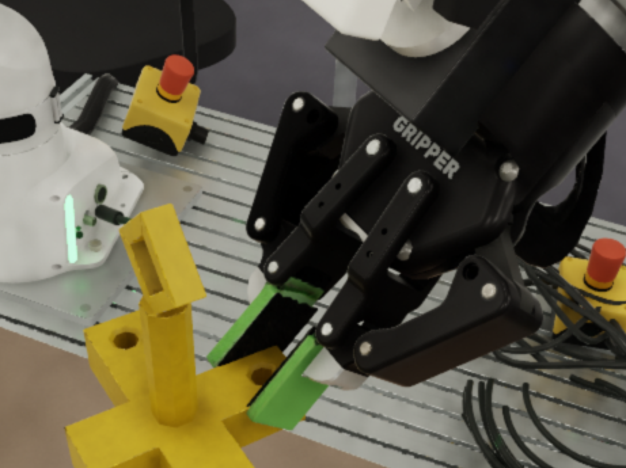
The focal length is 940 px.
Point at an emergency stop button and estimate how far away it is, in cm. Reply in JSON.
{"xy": [163, 92], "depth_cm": 109.4}
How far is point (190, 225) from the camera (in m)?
1.06
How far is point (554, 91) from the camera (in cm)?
28.7
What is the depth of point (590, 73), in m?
0.29
